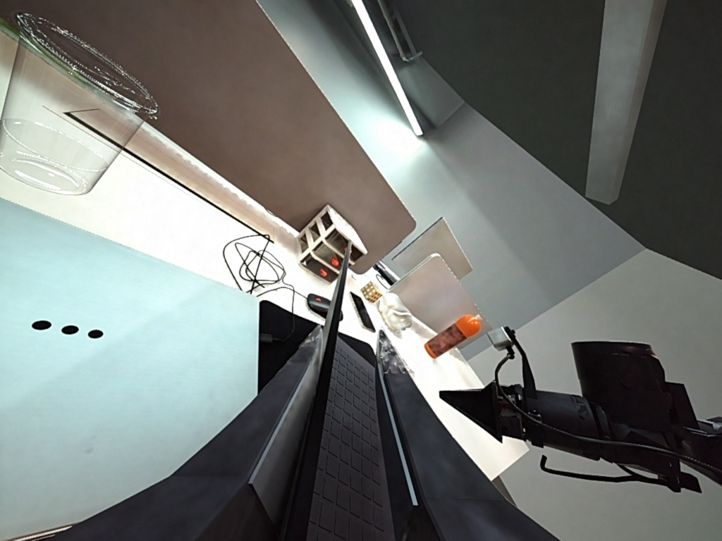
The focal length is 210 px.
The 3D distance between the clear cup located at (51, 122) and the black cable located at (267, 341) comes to 32 centimetres.
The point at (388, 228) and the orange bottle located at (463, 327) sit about 58 centimetres from each other.
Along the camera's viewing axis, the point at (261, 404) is 6 centimetres out.
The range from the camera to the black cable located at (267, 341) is 32 centimetres.
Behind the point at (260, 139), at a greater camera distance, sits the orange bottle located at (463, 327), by 45 centimetres.
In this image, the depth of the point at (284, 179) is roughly 60 centimetres.
